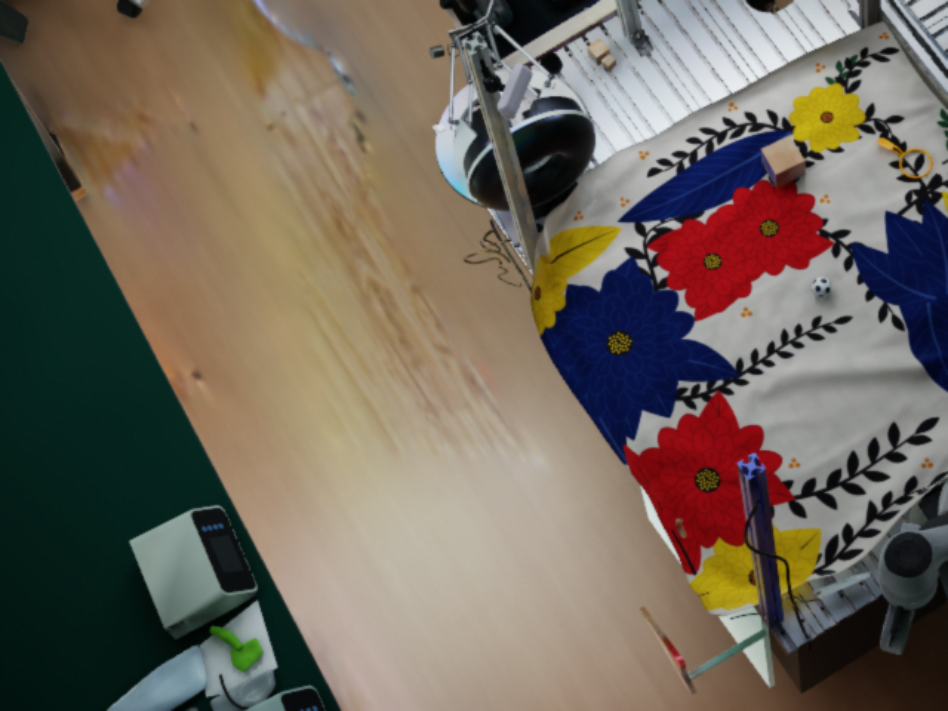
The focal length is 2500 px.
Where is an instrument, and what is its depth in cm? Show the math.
Position in the image: (177, 551)
Endpoints: (172, 518), (216, 618)
Apparent span = sqrt((216 - 172)**2 + (618 - 518)**2) = 109 px
Physical span ~ 19.2 cm
Depth = focal length * physical span / apparent span = 2500 * 19.2 / 109 = 440.4 cm
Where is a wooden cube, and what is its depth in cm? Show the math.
Position in the image: (787, 169)
Endpoints: (773, 142), (792, 180)
Apparent span = sqrt((792 - 773)**2 + (180 - 142)**2) = 42 px
Physical span ~ 8.0 cm
Depth = focal length * physical span / apparent span = 2500 * 8.0 / 42 = 476.2 cm
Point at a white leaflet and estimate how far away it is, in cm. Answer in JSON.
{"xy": [217, 649], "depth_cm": 437.4}
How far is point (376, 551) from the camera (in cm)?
519.4
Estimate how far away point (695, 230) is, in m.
4.537
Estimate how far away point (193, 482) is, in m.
4.497
